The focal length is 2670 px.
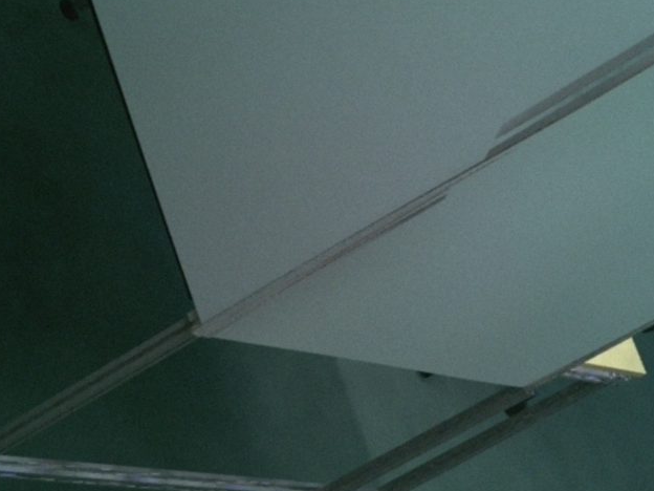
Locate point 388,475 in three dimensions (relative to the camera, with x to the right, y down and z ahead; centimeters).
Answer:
(13.6, 50.9, 591.6)

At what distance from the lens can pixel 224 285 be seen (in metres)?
4.120

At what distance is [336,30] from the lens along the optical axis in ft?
13.311

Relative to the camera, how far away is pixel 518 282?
4421 mm

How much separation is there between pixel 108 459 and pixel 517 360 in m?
0.825

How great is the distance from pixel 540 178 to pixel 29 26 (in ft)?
6.154

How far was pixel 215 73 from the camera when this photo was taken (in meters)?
4.178

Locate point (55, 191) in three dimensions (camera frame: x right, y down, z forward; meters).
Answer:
(-0.547, -0.108, 5.374)

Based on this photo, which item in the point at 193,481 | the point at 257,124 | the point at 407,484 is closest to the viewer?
the point at 257,124

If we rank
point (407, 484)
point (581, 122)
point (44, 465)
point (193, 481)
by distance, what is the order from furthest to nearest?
1. point (407, 484)
2. point (193, 481)
3. point (44, 465)
4. point (581, 122)

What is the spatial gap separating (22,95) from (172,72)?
1277 mm

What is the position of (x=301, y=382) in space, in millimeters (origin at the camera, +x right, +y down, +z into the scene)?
(-56, 297, 5804)

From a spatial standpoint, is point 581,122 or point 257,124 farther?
point 257,124

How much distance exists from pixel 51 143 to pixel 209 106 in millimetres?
1329

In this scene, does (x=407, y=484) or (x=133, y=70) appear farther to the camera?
(x=407, y=484)

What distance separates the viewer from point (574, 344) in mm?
4843

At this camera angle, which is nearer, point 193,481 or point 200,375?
point 193,481

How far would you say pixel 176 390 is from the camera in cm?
538.4

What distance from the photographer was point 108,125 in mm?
5667

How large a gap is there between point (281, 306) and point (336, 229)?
210mm

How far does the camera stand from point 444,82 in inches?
155.21

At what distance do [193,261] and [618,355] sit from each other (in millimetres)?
1289

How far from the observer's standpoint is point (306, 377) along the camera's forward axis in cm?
583.3
